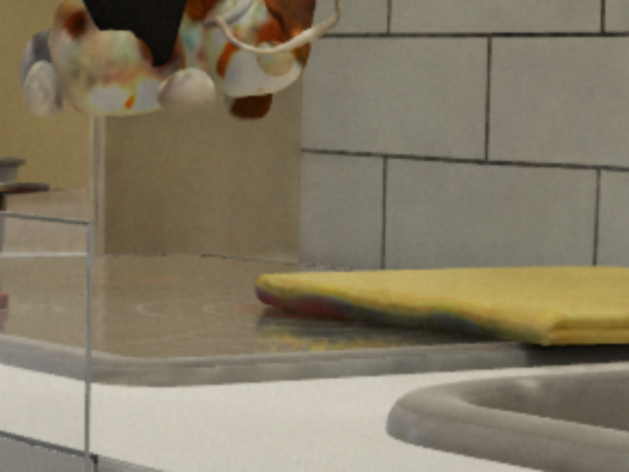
Q1. Need depth of the spot at [153, 133] from the camera. Round it.
A1. 0.79 m

Q2. How far away from the viewer does the spot at [556, 268] sit? Round it.
A2. 0.63 m

Q3. Report the depth value at the spot at [353, 329]. Round it.
A3. 0.53 m

Q4. What distance separates the spot at [136, 440] from the camera? Round it.
A4. 0.38 m

